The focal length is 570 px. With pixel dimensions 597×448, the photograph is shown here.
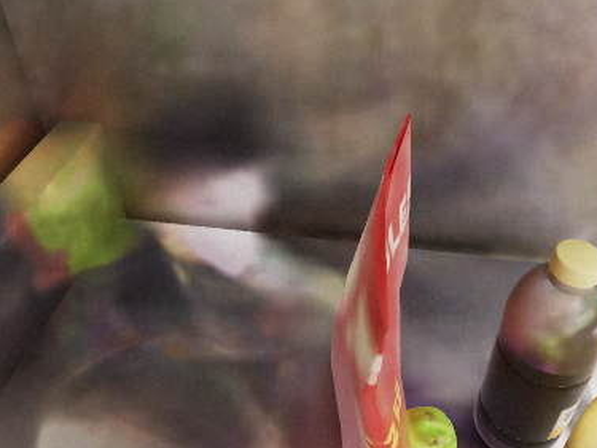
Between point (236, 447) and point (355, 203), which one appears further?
point (355, 203)

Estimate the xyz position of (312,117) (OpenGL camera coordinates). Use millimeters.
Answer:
(19, 129, -692)

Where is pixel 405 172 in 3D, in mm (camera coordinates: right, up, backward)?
(77, 36, -401)

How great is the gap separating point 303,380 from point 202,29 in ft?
1.30

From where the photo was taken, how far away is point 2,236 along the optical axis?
0.60 m

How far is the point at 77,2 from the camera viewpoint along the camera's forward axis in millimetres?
650

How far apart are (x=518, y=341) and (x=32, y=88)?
2.049 feet

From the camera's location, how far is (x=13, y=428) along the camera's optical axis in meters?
0.59

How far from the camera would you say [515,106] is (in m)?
0.64

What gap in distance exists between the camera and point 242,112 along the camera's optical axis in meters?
0.70

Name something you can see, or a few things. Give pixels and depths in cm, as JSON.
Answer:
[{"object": "dark sauce bottle", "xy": [530, 412], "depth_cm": 48.3}, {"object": "red food packet", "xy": [370, 391], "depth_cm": 32.8}]

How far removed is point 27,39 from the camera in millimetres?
690

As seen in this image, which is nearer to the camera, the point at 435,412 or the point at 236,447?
the point at 435,412

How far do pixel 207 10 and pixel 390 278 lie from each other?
38.8cm

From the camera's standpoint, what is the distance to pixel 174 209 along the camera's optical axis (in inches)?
32.61

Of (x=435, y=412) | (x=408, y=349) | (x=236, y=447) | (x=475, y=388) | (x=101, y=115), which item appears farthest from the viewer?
(x=101, y=115)

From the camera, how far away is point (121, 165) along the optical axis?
2.592 feet

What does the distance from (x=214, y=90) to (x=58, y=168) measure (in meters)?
0.19
